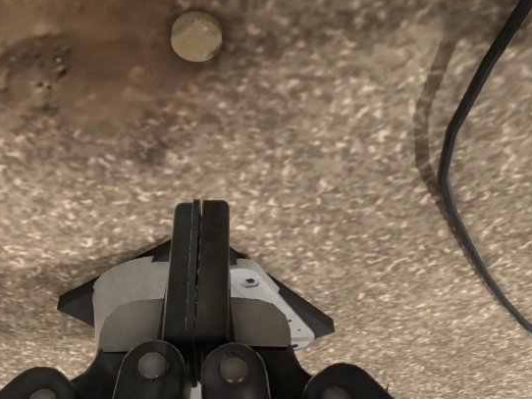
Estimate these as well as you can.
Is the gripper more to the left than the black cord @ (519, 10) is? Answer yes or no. Yes.
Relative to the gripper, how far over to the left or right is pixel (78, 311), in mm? left: 131
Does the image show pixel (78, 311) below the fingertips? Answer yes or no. Yes.
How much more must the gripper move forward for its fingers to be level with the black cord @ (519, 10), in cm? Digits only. 16.4
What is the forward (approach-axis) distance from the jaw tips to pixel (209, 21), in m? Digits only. 0.176
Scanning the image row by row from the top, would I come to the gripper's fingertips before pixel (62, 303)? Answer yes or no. Yes.
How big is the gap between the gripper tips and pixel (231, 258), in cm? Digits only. 31.8
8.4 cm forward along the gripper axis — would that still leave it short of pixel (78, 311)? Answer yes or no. Yes.
